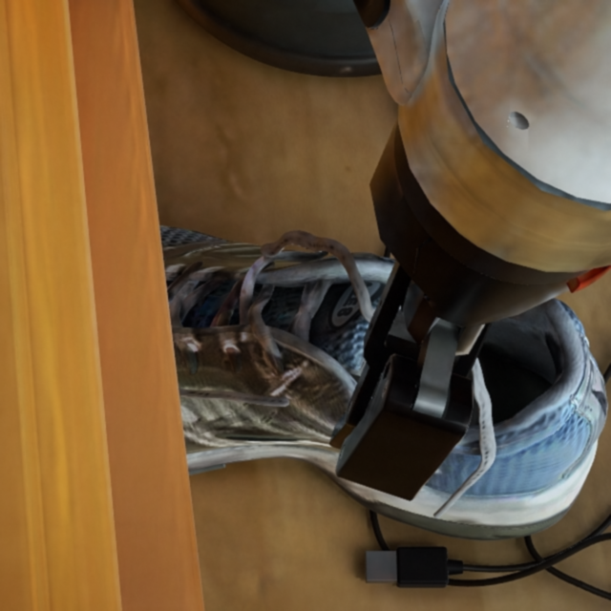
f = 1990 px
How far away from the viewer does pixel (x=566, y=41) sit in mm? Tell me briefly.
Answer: The camera is 449 mm from pixel (x=566, y=41).
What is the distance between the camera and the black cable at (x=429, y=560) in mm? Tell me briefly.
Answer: 773 mm from the camera.
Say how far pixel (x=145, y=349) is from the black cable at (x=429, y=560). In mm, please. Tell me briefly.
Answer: approx 375 mm
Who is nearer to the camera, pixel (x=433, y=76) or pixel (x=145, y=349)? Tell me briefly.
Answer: Pixel (x=145, y=349) sits closer.
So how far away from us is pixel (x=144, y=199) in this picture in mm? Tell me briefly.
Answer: Maybe 433 mm.
